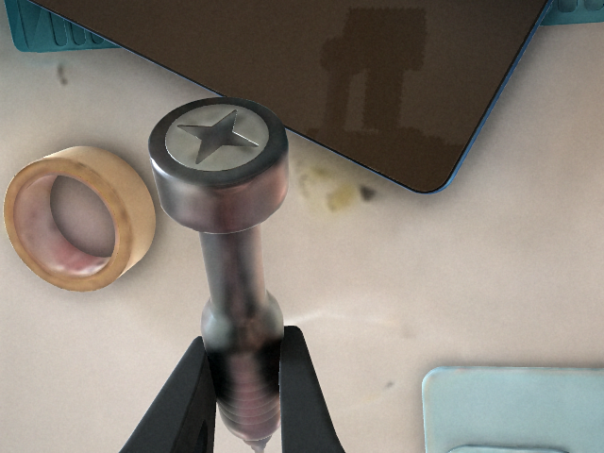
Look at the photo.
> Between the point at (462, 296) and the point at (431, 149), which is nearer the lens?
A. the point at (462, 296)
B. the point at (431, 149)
B
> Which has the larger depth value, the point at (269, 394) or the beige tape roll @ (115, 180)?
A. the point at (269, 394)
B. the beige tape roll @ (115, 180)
B
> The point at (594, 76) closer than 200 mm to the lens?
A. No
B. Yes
B
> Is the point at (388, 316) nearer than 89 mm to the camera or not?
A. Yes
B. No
B
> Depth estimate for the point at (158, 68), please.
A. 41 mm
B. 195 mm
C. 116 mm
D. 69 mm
B
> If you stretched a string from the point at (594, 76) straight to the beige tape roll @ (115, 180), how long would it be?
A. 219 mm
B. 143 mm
B
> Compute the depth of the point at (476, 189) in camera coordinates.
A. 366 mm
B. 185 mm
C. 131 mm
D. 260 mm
B
